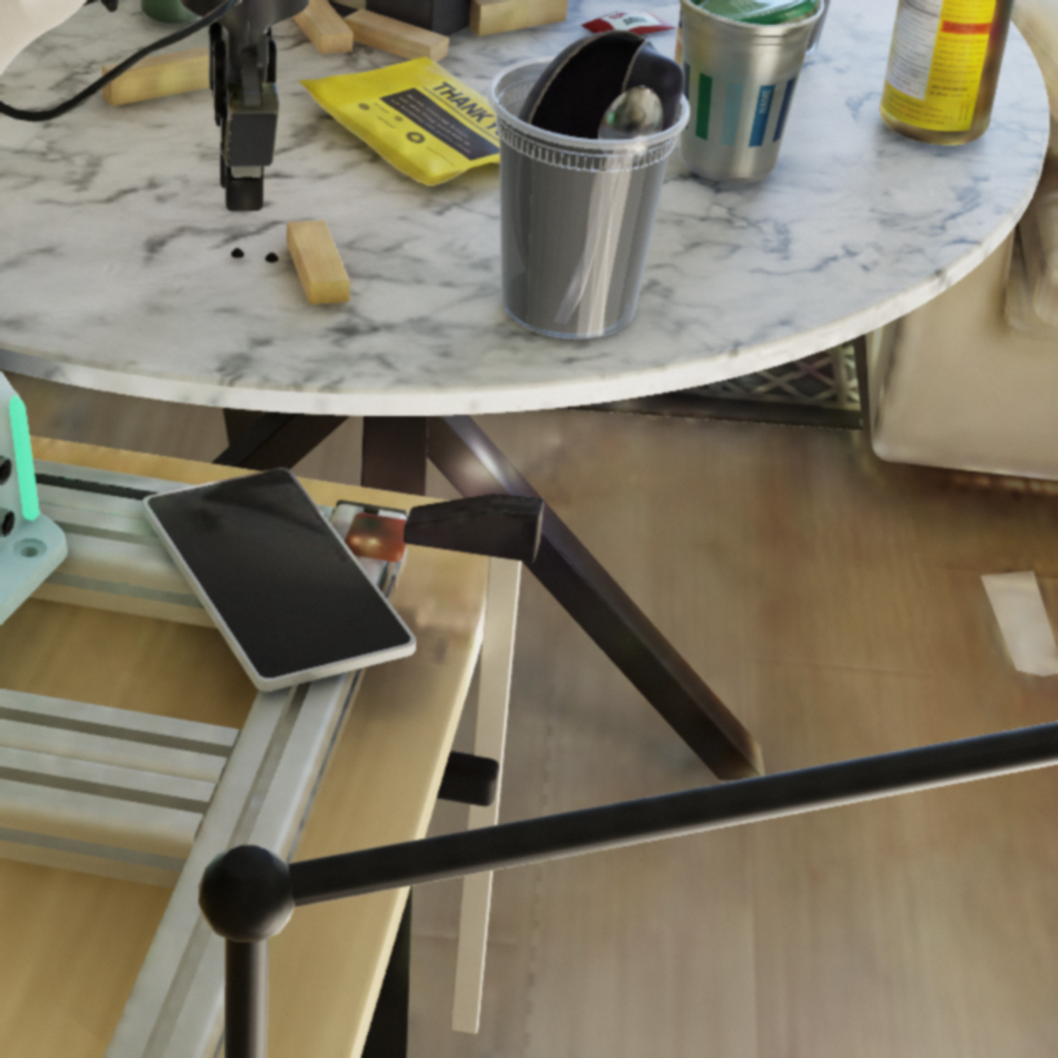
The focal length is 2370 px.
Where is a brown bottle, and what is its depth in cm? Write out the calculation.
Location: (940, 61)
Opposite edges: (888, 57), (998, 77)
Apparent size = sqrt((998 - 888)**2 + (77 - 57)**2) = 112 px
Physical size ~ 7.6 cm
Distance from the camera = focal length * physical size / apparent size = 2370 * 7.6 / 112 = 160.8 cm
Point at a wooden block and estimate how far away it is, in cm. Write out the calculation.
Location: (312, 250)
Opposite edges: (296, 269), (338, 254)
Apparent size = sqrt((338 - 296)**2 + (269 - 254)**2) = 45 px
Physical size ~ 2.7 cm
Distance from the camera = focal length * physical size / apparent size = 2370 * 2.7 / 45 = 142.2 cm
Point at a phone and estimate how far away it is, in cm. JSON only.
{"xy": [259, 602], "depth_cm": 113.4}
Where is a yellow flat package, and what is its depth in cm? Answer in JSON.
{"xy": [448, 113], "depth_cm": 157.9}
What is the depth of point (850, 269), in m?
1.481
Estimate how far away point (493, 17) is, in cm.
172.4
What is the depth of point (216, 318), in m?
1.372
